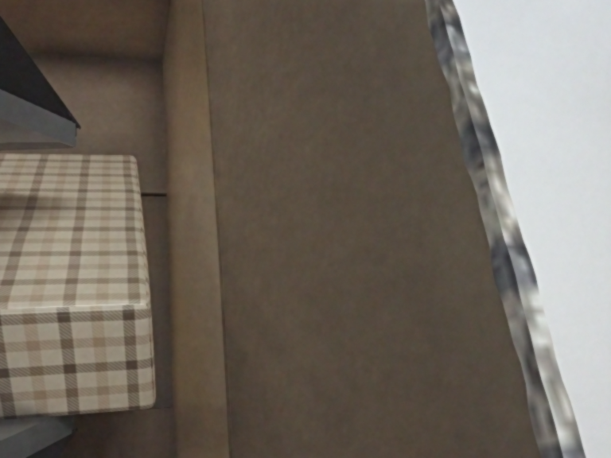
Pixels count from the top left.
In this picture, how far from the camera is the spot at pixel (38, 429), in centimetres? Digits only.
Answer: 13.5
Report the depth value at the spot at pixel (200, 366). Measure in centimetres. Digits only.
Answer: 15.0
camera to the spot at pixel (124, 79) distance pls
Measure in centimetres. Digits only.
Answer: 25.9
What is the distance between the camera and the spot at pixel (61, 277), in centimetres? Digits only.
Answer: 13.9
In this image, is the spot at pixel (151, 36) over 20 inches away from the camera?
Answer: no
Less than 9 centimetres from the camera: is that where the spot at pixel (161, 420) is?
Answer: no
